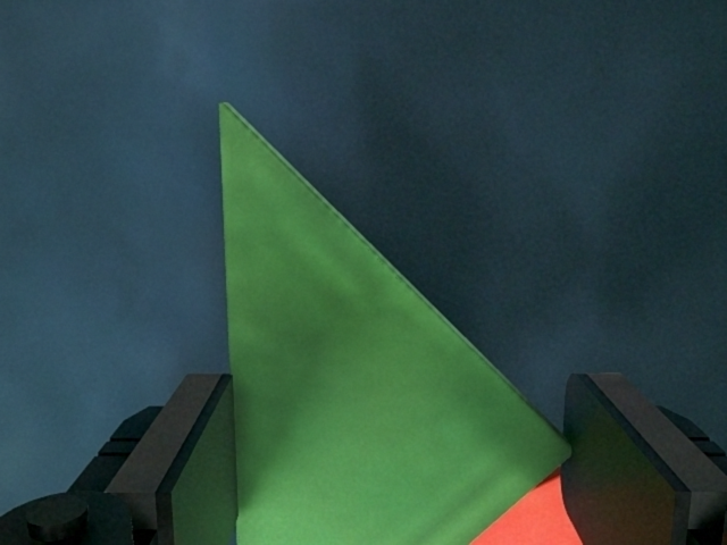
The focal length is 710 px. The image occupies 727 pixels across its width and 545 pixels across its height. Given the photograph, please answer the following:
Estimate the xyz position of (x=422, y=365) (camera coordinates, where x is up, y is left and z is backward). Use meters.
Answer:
(-0.013, -0.008, -0.101)

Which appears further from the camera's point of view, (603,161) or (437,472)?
(603,161)

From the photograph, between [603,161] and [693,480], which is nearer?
[693,480]

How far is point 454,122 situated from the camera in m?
0.131

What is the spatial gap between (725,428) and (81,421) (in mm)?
130

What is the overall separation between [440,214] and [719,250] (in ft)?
0.177

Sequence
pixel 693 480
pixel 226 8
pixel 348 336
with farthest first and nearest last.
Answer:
1. pixel 226 8
2. pixel 348 336
3. pixel 693 480

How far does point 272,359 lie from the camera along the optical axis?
10.1 centimetres

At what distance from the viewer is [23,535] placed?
0.061 m

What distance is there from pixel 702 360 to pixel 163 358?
10.7 cm

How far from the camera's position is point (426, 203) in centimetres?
13.4

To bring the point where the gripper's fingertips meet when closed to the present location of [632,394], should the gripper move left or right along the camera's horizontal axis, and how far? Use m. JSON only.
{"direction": "right", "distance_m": 0.030}

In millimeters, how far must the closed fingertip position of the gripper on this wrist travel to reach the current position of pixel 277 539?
24

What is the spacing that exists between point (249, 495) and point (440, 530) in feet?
0.095

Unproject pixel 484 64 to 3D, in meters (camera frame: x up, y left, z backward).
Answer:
(0.038, -0.022, -0.129)

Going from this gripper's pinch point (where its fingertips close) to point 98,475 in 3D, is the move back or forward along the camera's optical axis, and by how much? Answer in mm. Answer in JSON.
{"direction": "back", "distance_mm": 23}

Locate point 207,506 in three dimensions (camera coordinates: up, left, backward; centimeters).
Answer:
(-2.8, 1.9, -8.5)

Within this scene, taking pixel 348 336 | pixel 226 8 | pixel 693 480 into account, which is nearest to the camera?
pixel 693 480

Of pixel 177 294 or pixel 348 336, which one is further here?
pixel 177 294

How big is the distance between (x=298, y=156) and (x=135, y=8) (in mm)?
38

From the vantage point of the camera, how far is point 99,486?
0.079 meters

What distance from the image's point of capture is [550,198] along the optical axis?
0.134 metres

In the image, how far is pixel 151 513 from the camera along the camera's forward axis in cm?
7.0

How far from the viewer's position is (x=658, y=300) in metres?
0.138

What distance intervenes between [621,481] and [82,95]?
110mm

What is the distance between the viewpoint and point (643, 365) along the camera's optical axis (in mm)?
141

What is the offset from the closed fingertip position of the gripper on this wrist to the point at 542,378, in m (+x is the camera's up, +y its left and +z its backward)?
(0.004, -0.030, -0.038)
